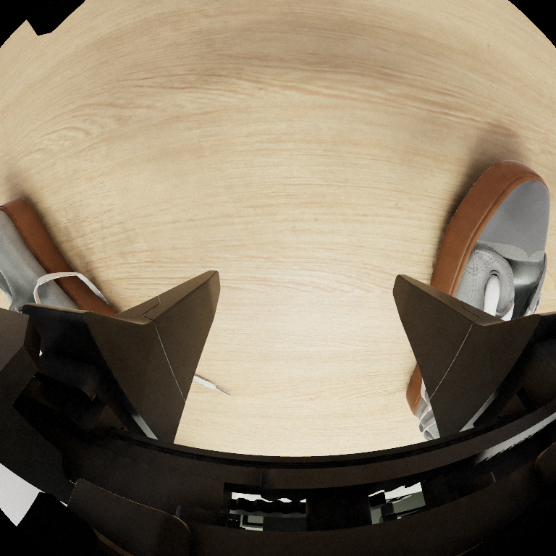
- Camera distance of the spot at pixel (169, 386), in cm? A rough figure will do.
- 7 cm
- How far apart are the spot at pixel (446, 350) and the spot at pixel (396, 287) in real space, point to point, in cm? A rough figure will do.
- 4 cm
- Tell me the distance between the camera and the spot at pixel (249, 297). [cm] A rough figure will do.
- 17 cm
- Find which of the spot at pixel (99, 245) and the spot at pixel (396, 287) lies farther from the camera.
- the spot at pixel (99, 245)
- distance camera the spot at pixel (300, 79)
[cm] A rough figure will do.
- 10 cm
